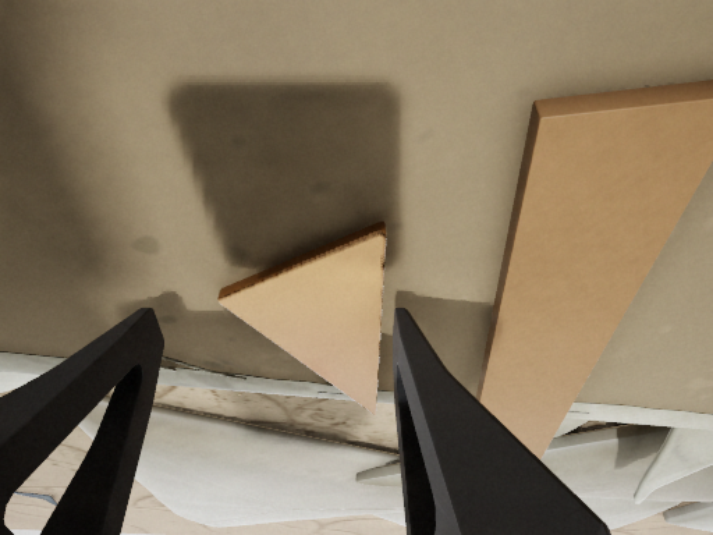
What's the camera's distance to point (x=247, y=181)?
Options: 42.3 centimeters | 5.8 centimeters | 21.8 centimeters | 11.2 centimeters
11.2 centimeters
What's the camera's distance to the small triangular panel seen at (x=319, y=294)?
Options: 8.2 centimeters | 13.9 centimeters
13.9 centimeters
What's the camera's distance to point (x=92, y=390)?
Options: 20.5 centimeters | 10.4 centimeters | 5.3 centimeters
10.4 centimeters
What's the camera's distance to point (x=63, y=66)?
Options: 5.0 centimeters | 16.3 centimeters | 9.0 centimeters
9.0 centimeters
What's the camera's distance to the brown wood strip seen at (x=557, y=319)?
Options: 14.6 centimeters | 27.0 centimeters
14.6 centimeters
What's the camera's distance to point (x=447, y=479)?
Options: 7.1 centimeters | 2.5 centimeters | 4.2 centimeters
7.1 centimeters
